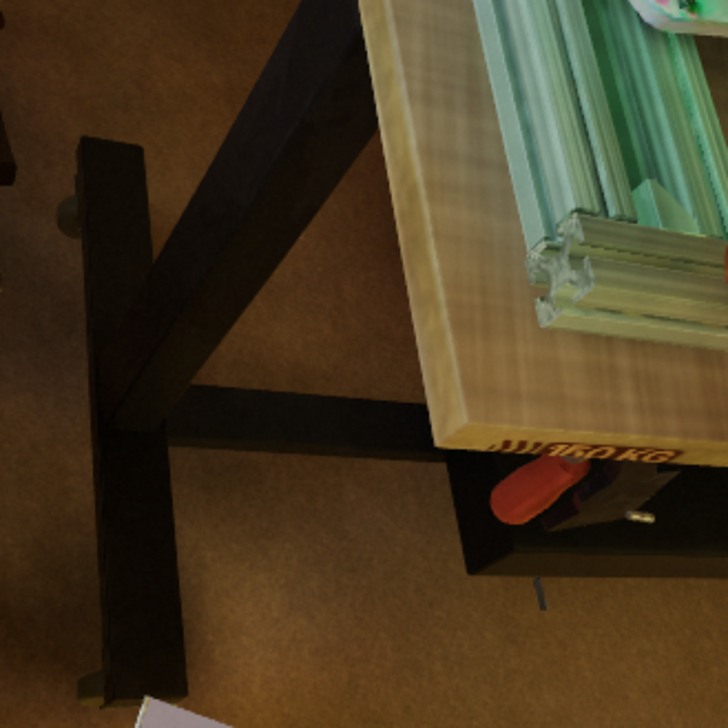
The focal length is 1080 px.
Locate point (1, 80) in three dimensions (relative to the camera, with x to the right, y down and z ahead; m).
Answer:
(-0.449, -0.349, 1.342)

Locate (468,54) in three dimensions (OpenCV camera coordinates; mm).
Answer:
(52, -157, 580)

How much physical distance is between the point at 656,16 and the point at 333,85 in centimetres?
18.3

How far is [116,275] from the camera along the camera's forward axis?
1.128 meters

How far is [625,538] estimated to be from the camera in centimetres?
118.6

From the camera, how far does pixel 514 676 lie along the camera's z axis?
4.259ft

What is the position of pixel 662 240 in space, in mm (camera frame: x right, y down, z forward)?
(136, -56, 521)

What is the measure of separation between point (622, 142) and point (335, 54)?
0.175 meters

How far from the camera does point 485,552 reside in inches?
45.24

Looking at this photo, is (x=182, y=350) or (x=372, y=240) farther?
(x=372, y=240)

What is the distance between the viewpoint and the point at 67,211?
121.4cm

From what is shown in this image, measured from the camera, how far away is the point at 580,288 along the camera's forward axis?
49.3cm

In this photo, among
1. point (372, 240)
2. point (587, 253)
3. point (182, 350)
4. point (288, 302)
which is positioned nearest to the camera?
point (587, 253)

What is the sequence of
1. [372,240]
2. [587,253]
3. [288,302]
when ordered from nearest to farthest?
[587,253] → [288,302] → [372,240]

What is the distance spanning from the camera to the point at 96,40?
4.732 ft

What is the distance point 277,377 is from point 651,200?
843 mm

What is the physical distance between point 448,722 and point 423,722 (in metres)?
0.033

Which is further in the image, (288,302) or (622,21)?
(288,302)

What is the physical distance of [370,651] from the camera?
122.1 centimetres

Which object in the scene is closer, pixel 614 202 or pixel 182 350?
pixel 614 202

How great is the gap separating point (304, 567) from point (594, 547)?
32.2 centimetres

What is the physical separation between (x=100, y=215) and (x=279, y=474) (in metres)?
0.361

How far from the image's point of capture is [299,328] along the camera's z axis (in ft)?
4.543
